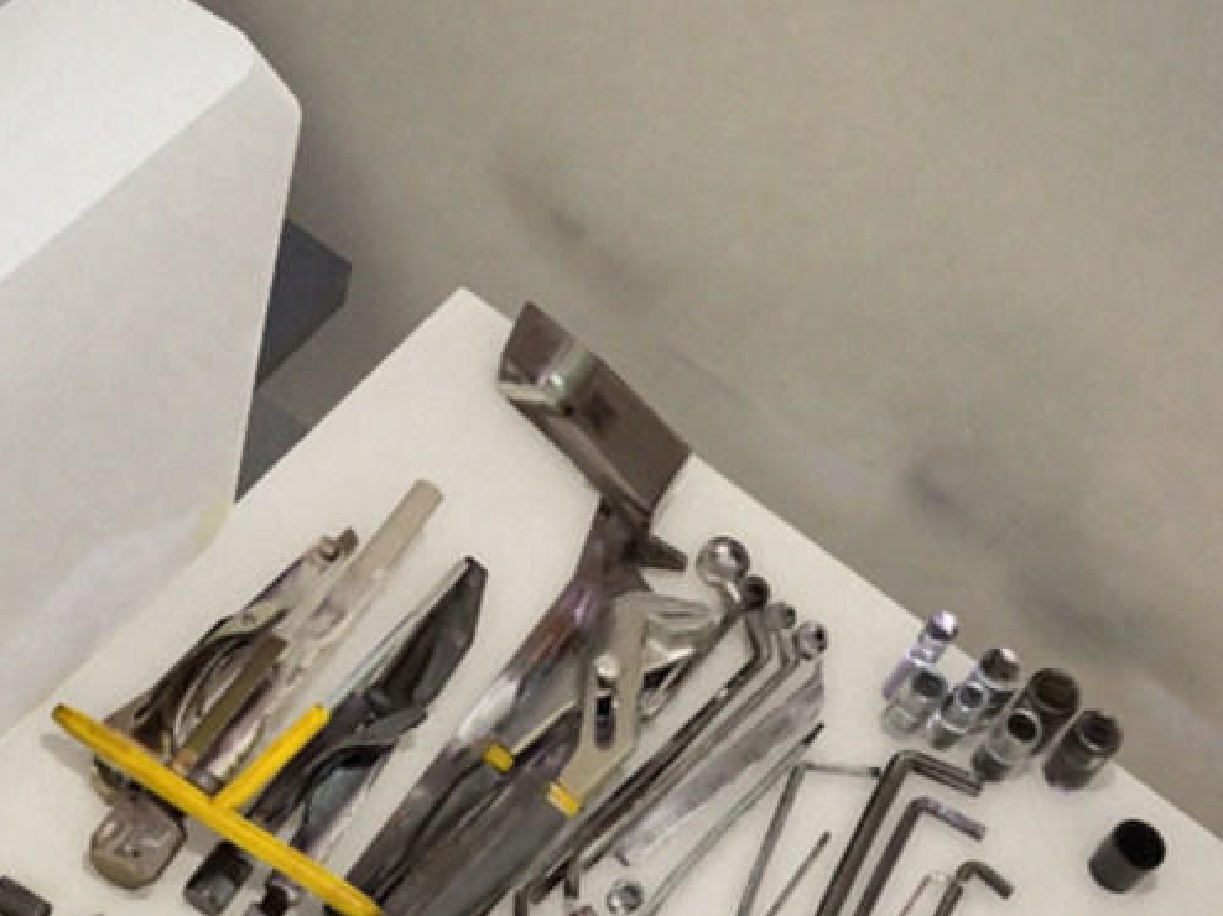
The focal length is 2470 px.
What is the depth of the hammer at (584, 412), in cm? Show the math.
True size ≈ 10.7 cm
Endpoints: (509, 336), (673, 501)
Apparent size = √((673 − 509)² + (501 − 336)²) = 233 px
Depth = focal length × true size / apparent size = 2470 × 10.7 / 233 = 113.4 cm
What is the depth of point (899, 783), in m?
1.049
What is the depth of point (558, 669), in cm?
105.0
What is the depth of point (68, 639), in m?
0.960
